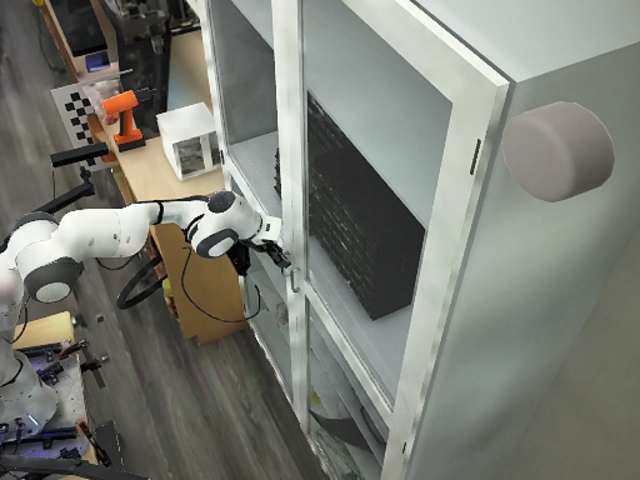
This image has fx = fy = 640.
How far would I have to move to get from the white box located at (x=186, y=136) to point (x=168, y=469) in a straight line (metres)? roughly 1.37 meters
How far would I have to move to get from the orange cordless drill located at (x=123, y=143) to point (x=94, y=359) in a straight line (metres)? roughly 0.89 meters
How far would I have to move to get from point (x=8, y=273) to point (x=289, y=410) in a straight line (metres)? roughly 1.69 meters
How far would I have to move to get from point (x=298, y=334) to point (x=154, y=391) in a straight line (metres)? roughly 1.10 meters
